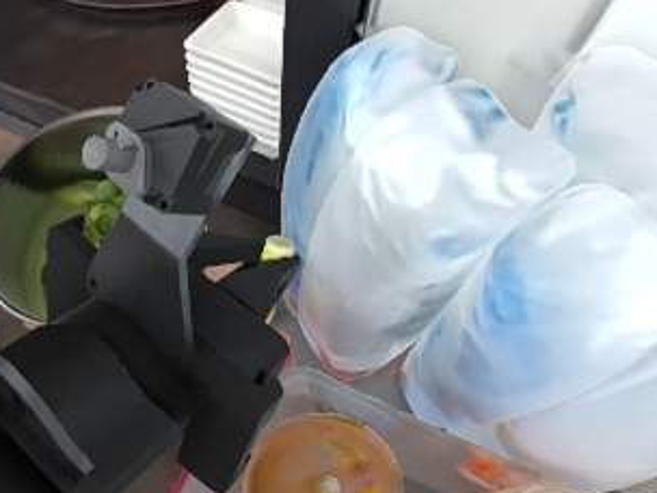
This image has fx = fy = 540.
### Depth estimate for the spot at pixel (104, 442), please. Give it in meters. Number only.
0.129

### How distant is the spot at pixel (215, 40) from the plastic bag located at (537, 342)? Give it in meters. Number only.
0.292

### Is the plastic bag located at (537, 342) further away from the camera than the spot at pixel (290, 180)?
nope

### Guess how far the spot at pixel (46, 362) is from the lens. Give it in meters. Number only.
0.132

